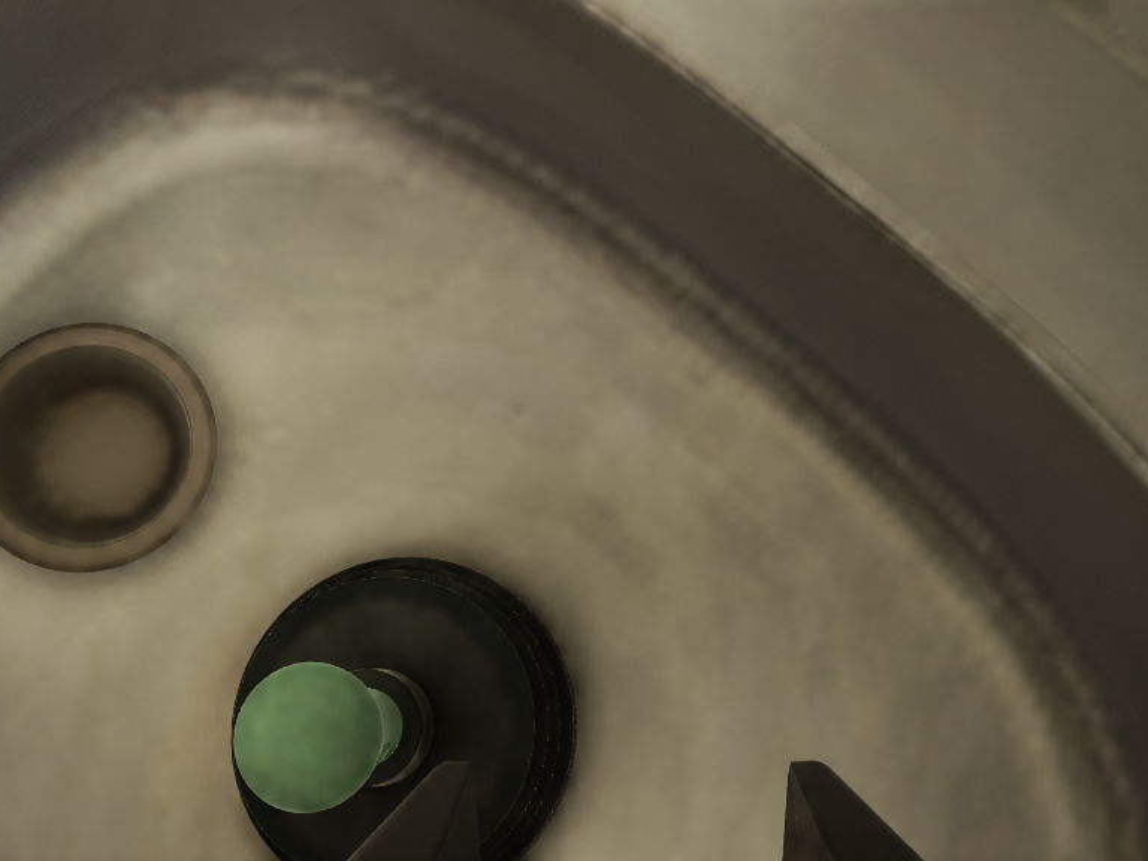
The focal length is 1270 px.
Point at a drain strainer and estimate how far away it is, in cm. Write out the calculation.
Pixel: (87, 470)
Edge pixels: (85, 322), (85, 572)
Size in pixels = 572 - 322 = 250 px
Physical size ≈ 6.9 cm
Depth = focal length × physical size / size in pixels = 1270 × 6.9 / 250 = 35.1 cm
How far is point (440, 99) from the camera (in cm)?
37.1
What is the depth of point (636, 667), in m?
0.36
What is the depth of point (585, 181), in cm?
36.7
